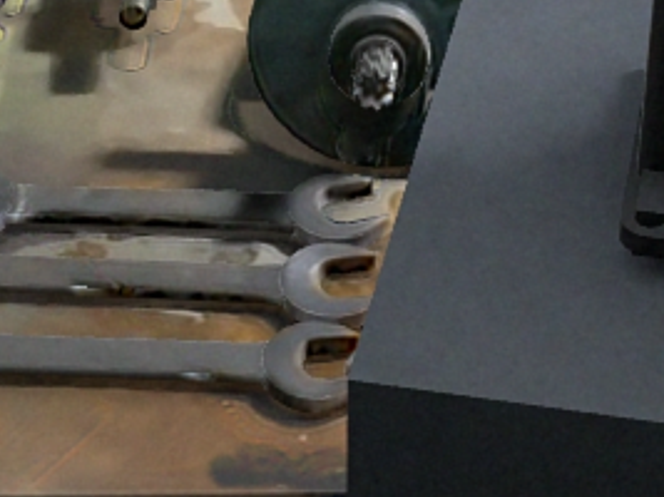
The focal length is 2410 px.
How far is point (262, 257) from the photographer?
708 mm

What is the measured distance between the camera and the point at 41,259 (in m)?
0.696

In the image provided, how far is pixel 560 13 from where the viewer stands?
467mm

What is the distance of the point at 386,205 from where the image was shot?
727 mm

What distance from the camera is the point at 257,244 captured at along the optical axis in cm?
71.2

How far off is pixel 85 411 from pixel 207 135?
0.428 ft

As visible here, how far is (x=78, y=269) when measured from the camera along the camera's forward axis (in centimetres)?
69.3

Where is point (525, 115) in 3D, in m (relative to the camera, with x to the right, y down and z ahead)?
(0.035, -0.024, 0.440)

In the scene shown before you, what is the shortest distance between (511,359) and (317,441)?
0.263 meters

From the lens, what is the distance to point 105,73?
78.2 centimetres

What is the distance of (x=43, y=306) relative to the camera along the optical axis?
690mm

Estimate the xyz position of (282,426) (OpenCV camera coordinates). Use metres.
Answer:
(-0.013, 0.048, 0.651)

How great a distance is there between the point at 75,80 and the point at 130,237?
3.33 inches

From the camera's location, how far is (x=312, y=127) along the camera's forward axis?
2.404ft

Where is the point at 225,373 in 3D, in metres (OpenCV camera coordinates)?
(-0.029, 0.034, 0.659)
